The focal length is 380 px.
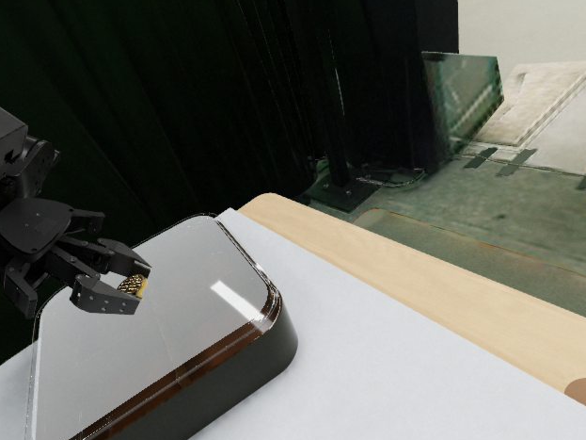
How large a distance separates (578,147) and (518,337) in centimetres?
146.6

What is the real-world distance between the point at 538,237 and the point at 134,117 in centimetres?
134.9

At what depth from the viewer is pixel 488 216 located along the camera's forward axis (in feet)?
4.368

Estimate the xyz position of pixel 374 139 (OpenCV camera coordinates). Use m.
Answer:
(0.347, -0.346, 1.643)

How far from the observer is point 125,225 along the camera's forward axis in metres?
1.466

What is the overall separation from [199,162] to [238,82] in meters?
0.334

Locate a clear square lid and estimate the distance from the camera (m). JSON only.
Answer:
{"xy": [166, 335], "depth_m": 0.362}

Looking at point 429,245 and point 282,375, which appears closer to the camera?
point 282,375

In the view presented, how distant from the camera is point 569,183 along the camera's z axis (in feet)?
4.427

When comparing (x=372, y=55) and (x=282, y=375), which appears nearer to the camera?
(x=282, y=375)

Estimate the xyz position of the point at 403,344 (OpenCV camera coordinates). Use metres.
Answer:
(0.110, 0.123, 0.384)

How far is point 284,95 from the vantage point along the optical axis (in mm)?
1587

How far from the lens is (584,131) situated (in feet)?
5.121

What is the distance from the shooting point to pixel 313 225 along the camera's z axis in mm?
607

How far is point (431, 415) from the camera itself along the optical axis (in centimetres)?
32.7

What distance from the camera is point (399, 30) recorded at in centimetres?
133.1

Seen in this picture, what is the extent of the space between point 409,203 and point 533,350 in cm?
118.0
